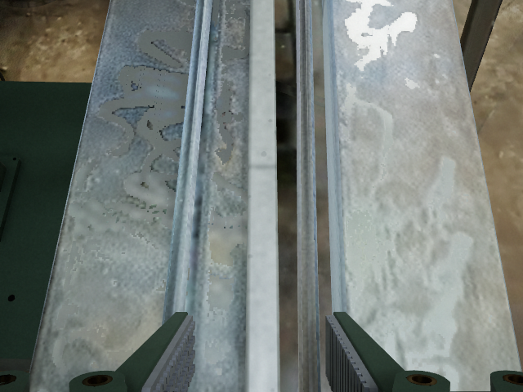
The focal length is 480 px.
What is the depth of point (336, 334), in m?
0.151
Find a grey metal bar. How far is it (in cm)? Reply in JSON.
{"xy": [263, 318], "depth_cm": 18.6}
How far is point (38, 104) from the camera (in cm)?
95.9
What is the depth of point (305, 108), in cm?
24.8
